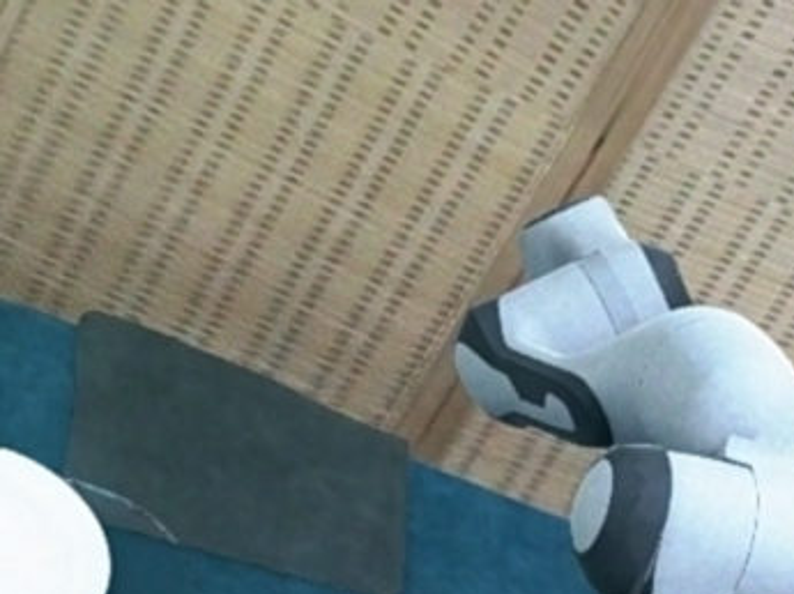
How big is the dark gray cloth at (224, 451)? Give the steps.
Actual size: about 29.3 cm
Endpoints: (72, 409), (407, 502)
Size in the image = sqrt((407 - 72)^2 + (502 - 409)^2) = 348 px
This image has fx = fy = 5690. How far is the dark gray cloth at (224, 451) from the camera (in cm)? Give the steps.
Depth = focal length * actual size / size in the image = 5690 * 29.3 / 348 = 479.1 cm
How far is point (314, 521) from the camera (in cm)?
473.1
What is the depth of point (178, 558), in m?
4.64
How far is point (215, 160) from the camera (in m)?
5.02
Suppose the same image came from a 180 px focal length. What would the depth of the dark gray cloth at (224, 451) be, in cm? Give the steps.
Depth = focal length * actual size / size in the image = 180 * 29.3 / 348 = 15.2 cm
